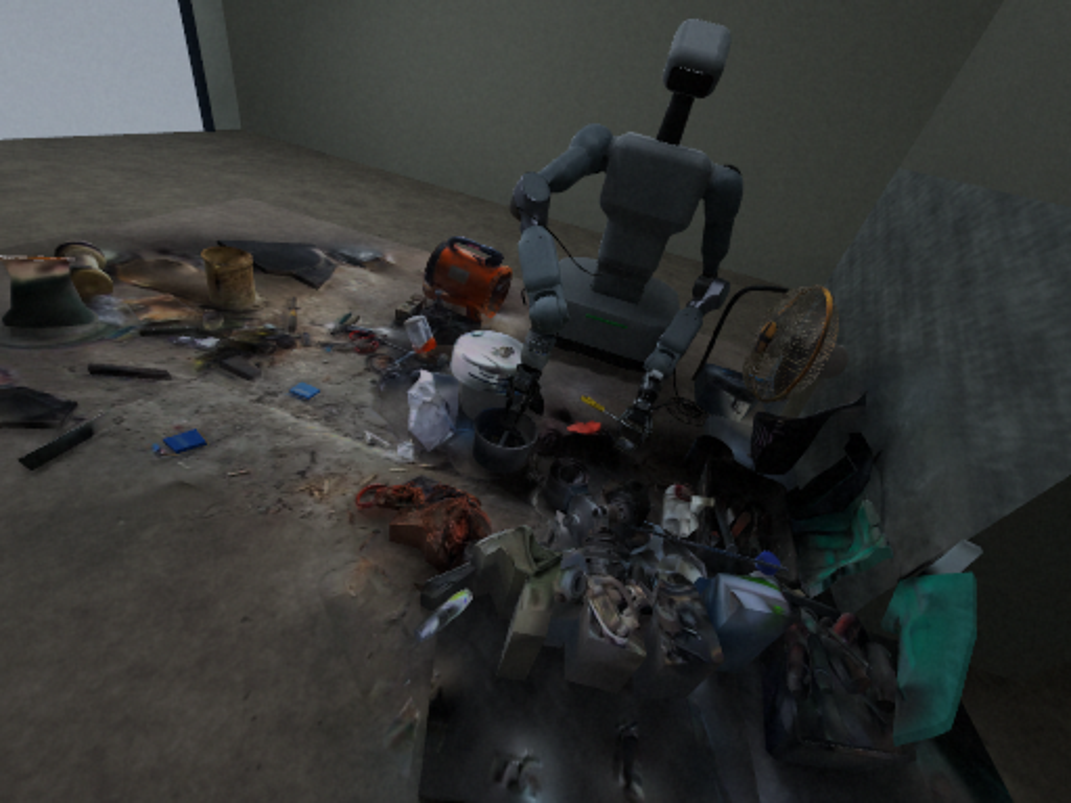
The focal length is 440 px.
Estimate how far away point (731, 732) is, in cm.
79.1
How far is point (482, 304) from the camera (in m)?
1.724
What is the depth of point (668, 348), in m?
1.500
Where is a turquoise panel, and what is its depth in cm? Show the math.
Position in the image: (933, 643)
Edge pixels: (920, 739), (933, 562)
Size in the image = √((933 − 920)² + (739 − 562)²) = 177 px
Physical size ≈ 32.2 cm
Depth = focal length × physical size / size in the image = 440 × 32.2 / 177 = 80.0 cm
